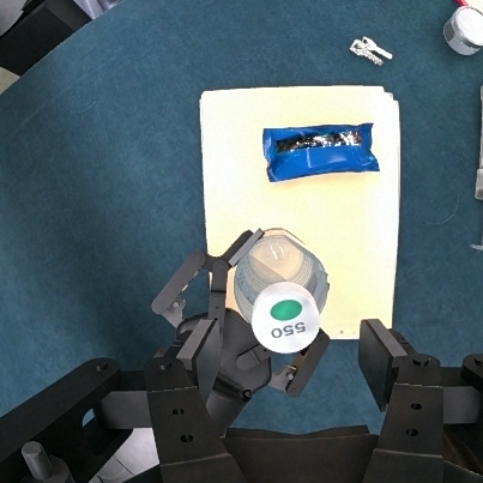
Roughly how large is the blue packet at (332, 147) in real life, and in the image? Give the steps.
Actual span ~ 12.3 cm
Edges: (263, 155), (372, 144)
Span in the image = sqrt((372 - 263)**2 + (155 - 144)**2) = 110 px
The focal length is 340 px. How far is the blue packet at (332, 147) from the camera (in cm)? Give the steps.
Distance from the camera = focal length * actual span / span in the image = 340 * 12.3 / 110 = 38.0 cm
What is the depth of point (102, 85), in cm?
37.1
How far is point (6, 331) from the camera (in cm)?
36.6
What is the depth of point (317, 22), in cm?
37.6
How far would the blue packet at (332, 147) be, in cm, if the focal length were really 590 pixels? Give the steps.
Distance from the camera = focal length * actual span / span in the image = 590 * 12.3 / 110 = 66.0 cm
